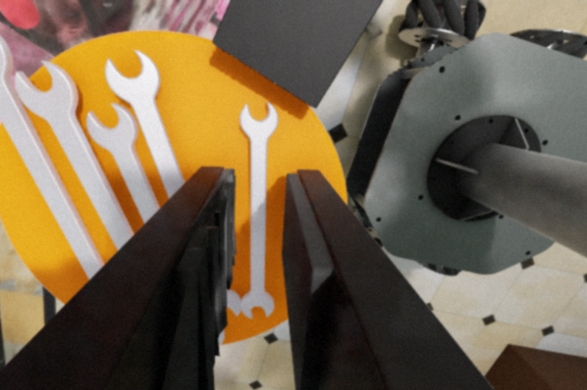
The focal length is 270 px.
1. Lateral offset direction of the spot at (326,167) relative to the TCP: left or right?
right
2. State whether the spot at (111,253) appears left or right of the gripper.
left
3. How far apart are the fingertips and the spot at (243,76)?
about 4 centimeters
